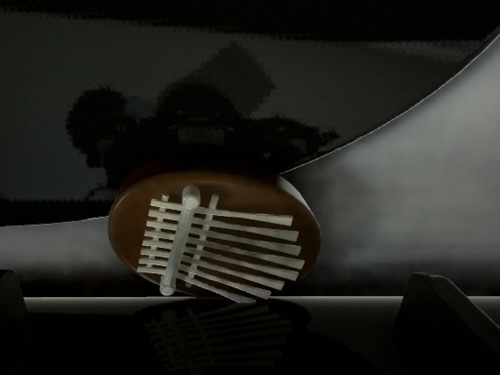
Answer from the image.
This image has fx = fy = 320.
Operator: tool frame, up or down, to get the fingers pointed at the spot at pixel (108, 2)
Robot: up
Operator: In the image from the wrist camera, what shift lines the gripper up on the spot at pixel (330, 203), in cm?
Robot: 4.5 centimetres to the right / 0.0 centimetres up
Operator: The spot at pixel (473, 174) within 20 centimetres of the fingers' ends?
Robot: yes
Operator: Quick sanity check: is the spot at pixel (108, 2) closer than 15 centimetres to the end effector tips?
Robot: yes
